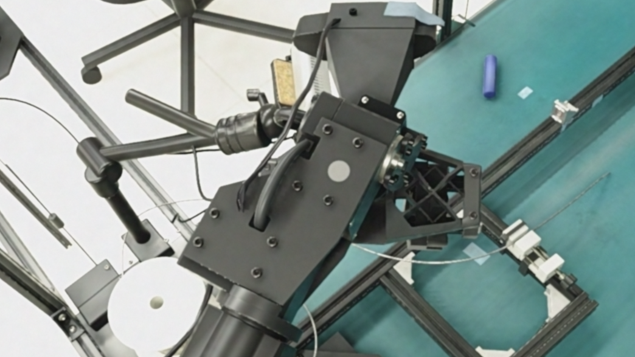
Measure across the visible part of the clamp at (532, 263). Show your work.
Physical size ≈ 3.8 cm
Endpoints: (522, 274), (546, 250)
Size in pixels = sqrt((546 - 522)^2 + (274 - 250)^2) = 34 px
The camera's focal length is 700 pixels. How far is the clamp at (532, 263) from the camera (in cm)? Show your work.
Depth = focal length * physical size / size in pixels = 700 * 3.8 / 34 = 78.2 cm
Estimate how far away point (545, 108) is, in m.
0.880
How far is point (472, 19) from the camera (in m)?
0.962
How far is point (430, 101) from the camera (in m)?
0.905
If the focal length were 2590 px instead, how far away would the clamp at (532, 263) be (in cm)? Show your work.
Depth = focal length * physical size / size in pixels = 2590 * 3.8 / 34 = 289.5 cm
